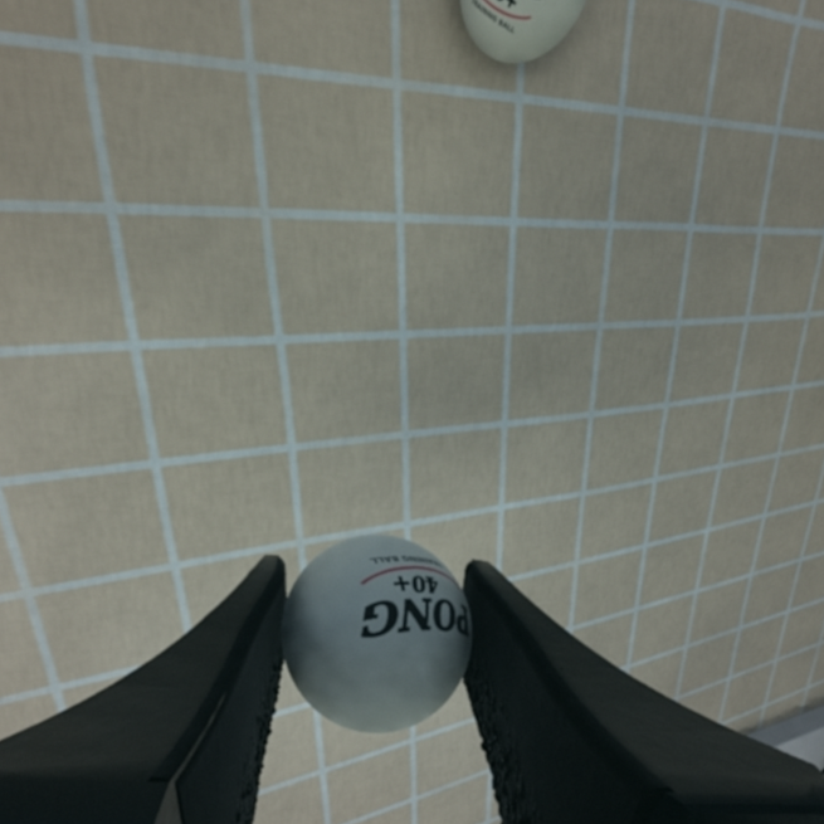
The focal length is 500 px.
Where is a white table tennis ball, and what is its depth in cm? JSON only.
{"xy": [404, 618], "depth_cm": 8.8}
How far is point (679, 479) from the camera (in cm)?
27.1
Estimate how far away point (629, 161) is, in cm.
20.8
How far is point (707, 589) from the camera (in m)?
0.31
